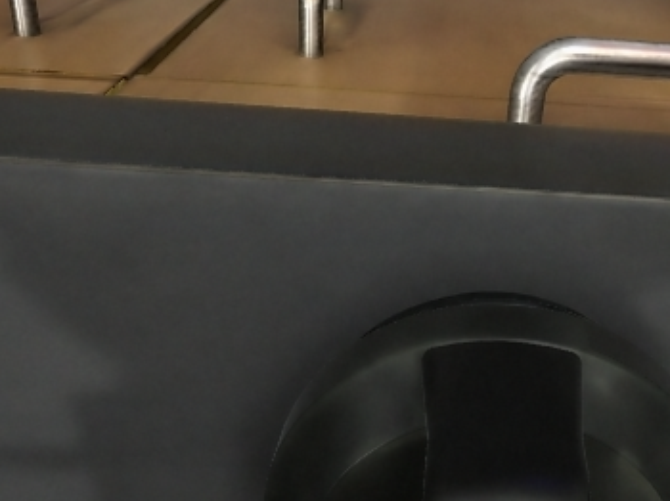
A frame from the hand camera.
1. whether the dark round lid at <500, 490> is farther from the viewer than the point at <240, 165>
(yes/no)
No
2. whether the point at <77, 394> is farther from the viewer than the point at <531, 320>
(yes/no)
Yes
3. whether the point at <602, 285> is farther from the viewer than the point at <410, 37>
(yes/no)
No
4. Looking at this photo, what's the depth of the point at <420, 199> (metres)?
0.143 m
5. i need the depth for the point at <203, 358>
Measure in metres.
0.160 m
